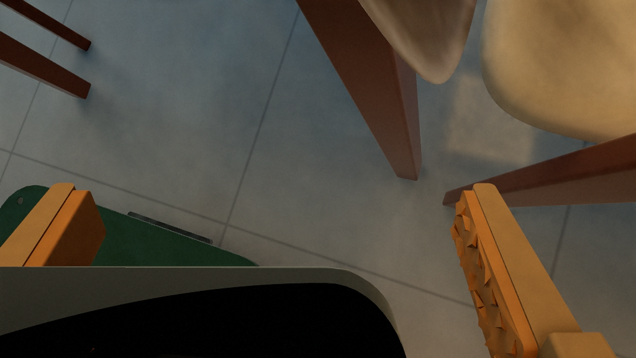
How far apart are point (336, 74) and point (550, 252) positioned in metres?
0.506

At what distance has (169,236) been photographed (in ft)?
2.163

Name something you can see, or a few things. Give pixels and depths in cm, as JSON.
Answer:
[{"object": "chair", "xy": [27, 8], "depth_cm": 96.1}]

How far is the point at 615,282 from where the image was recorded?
0.738 meters

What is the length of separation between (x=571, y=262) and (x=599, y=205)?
106mm

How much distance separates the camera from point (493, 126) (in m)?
0.830

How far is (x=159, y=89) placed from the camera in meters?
1.020

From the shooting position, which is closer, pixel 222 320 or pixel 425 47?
pixel 222 320

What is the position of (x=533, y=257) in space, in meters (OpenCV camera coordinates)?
(0.035, 0.013, 0.076)

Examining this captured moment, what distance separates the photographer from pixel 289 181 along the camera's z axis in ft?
2.970

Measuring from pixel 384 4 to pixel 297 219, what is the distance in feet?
2.446

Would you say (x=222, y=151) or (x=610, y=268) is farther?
(x=222, y=151)

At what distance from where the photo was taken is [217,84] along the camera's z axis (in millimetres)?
986

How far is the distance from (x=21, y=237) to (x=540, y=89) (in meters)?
0.385

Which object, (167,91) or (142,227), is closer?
(142,227)

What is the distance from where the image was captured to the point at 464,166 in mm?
829

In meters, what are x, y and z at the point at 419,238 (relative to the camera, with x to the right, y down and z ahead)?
(0.182, 0.107, 0.825)

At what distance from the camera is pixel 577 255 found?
75.9 cm
